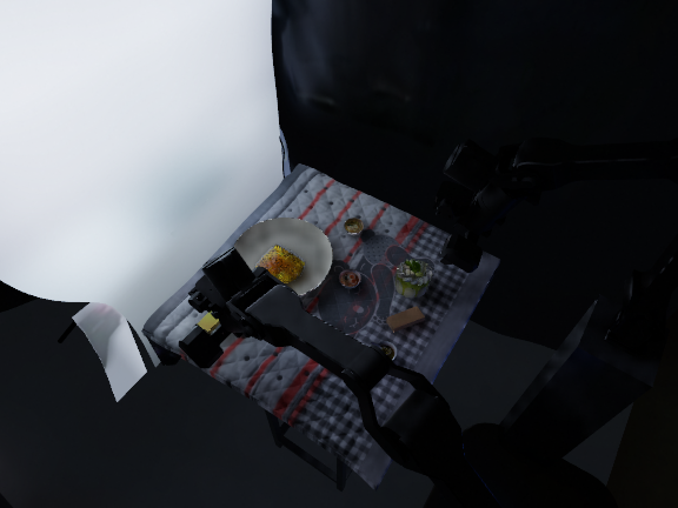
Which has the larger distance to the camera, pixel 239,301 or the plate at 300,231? plate at 300,231
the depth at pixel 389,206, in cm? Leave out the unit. 112.9
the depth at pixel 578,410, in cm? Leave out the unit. 106.5
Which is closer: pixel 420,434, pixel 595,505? pixel 420,434
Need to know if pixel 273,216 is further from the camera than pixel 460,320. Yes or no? yes
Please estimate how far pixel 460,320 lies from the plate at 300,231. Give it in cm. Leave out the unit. 37.5
